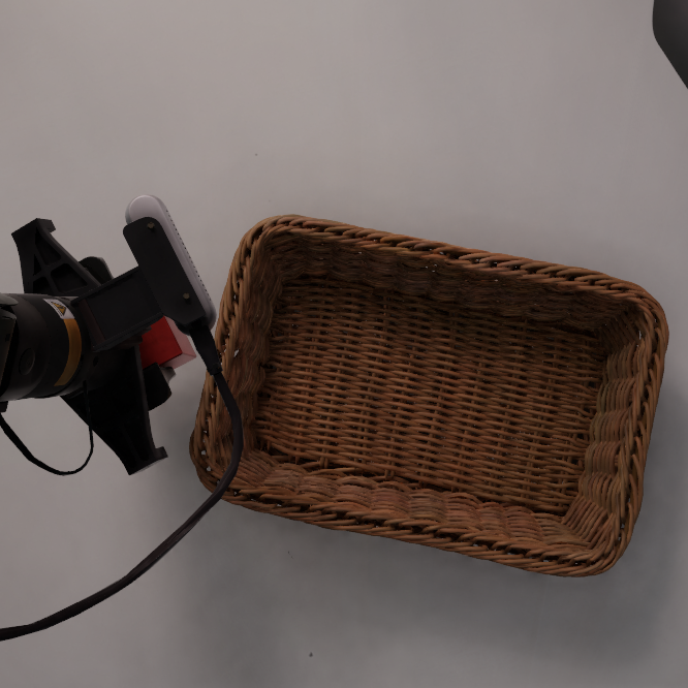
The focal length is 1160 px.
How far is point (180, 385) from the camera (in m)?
0.85
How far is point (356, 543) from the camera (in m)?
0.83
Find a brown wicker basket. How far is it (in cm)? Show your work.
Location: (598, 477)
Edge pixels: (404, 541), (460, 246)
Apparent span = sqrt((460 - 404)^2 + (541 - 246)^2) = 300 px
Actual span: about 20.0 cm
Depth = focal length * actual span / apparent span = 1160 * 20.0 / 300 = 77.3 cm
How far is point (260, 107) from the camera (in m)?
0.87
